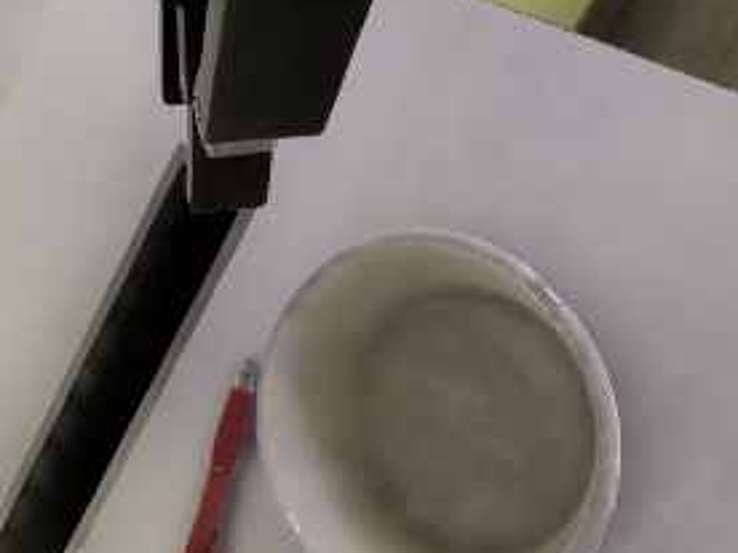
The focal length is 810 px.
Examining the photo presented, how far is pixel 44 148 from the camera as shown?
499 millimetres

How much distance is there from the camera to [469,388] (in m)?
0.33

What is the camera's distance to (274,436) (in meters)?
0.31

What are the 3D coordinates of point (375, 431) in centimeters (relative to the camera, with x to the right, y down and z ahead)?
(-0.1, 6.1, 33.9)

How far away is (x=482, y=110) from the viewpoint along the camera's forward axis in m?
0.34

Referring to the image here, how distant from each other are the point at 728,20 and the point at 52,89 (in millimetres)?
942

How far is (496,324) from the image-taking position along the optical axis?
31.9 centimetres

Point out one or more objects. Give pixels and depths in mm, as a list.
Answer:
- white bowl [474, 519]: 318 mm

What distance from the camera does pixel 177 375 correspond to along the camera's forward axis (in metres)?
0.42

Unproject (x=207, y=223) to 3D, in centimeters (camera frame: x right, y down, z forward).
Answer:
(-9.9, -3.3, 47.2)

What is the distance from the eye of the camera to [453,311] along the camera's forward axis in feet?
1.07

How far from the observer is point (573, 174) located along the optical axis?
32.2cm
